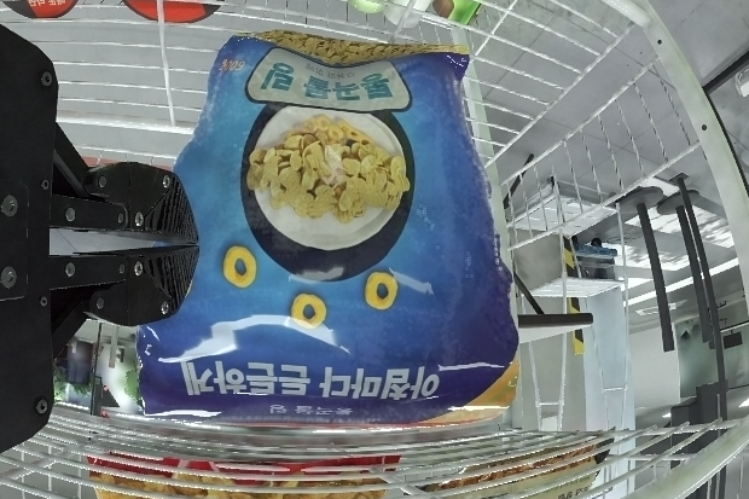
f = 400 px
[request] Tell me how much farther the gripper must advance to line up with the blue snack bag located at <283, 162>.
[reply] 3.2 centimetres
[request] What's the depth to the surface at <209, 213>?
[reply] 23.2 centimetres
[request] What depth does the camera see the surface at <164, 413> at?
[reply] 23.4 centimetres
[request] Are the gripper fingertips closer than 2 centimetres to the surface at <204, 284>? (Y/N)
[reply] N
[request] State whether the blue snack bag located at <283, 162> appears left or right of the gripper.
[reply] Right
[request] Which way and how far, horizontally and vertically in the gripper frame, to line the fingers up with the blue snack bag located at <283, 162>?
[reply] Right by 4.2 centimetres; up by 4.8 centimetres
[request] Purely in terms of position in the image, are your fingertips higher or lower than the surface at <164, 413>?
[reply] Higher
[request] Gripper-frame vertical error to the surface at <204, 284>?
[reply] Down by 2.3 centimetres
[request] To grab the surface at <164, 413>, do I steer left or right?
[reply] Left
